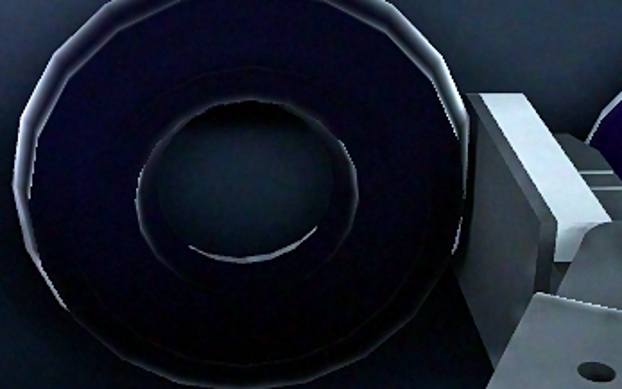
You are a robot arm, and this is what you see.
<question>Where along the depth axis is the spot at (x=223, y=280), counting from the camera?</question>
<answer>About 15.4 centimetres.</answer>
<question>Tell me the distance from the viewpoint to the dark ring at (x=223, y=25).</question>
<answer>About 13.6 centimetres.</answer>
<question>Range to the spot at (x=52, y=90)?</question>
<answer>About 14.2 centimetres.</answer>
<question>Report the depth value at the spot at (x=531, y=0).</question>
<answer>About 15.5 centimetres.</answer>
